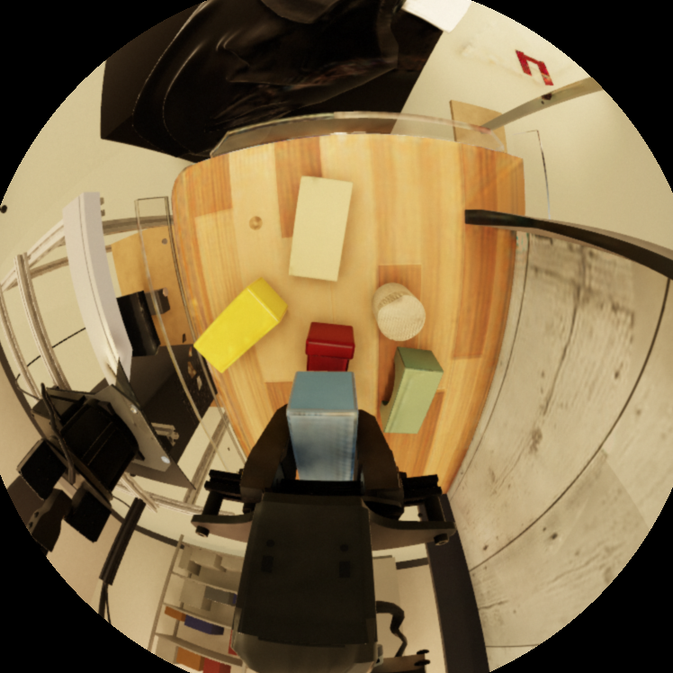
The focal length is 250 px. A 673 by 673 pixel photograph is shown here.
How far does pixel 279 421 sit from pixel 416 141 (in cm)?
17.9

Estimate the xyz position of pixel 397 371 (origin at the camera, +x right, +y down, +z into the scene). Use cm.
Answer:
(4.2, 2.4, 17.0)

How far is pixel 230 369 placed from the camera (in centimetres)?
19.1

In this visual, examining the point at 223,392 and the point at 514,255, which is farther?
the point at 223,392

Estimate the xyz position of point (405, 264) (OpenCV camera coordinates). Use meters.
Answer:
(0.045, -0.047, 0.155)

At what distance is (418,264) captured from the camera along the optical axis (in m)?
0.154

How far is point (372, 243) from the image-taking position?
0.490 feet

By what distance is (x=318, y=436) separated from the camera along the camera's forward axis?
9.9 cm

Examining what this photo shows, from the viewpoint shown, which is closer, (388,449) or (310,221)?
(388,449)

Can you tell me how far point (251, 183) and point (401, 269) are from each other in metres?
0.112

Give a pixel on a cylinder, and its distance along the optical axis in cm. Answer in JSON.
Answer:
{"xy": [393, 315], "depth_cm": 13.8}

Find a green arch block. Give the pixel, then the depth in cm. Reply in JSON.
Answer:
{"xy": [409, 417], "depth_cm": 17.2}

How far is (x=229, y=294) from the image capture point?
0.539 ft

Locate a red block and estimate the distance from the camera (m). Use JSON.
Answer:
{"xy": [322, 337], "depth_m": 0.150}

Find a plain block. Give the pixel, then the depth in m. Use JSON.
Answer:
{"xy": [326, 241], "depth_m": 0.136}

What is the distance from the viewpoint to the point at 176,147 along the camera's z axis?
0.213 meters

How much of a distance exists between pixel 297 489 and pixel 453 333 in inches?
5.91

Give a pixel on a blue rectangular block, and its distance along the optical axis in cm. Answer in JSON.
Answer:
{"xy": [327, 405], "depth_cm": 9.6}

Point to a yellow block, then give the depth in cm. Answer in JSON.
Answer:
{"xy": [254, 299], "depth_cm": 13.6}

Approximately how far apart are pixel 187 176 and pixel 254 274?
89 millimetres

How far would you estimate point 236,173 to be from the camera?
0.129 m

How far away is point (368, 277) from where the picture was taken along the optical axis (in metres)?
0.159

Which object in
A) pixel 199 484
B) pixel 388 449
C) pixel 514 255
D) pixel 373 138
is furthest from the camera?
pixel 199 484
